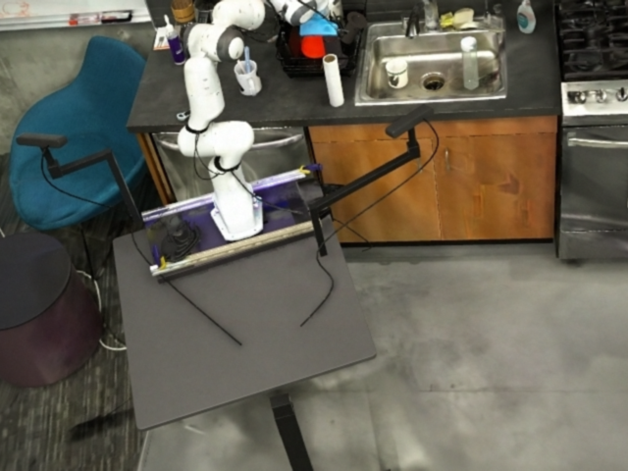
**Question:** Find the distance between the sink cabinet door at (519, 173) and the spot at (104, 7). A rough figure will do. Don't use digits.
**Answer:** one hundred ninety-three centimetres

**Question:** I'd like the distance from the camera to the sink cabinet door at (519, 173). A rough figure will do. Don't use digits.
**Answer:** three hundred eighty-nine centimetres

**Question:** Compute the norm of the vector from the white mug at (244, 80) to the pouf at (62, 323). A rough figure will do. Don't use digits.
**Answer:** one hundred twenty-two centimetres

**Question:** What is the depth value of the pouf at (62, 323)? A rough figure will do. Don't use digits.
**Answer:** four hundred six centimetres

